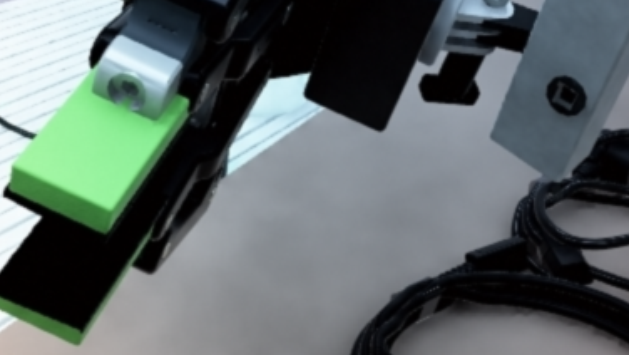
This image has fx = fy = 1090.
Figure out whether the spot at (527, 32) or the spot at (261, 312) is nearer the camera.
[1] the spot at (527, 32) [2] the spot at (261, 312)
[1]

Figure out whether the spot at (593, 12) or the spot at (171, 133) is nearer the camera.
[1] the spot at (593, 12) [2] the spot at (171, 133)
[2]

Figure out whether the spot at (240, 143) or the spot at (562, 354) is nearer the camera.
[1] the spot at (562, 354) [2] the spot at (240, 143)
[1]

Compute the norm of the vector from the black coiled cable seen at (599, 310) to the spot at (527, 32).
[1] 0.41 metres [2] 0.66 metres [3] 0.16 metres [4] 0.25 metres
[4]

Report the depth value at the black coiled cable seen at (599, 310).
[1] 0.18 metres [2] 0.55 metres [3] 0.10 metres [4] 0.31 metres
[2]

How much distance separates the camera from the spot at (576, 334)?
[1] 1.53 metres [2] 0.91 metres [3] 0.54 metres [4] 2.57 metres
[3]

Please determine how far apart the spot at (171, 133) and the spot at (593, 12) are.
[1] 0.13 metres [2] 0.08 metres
[1]

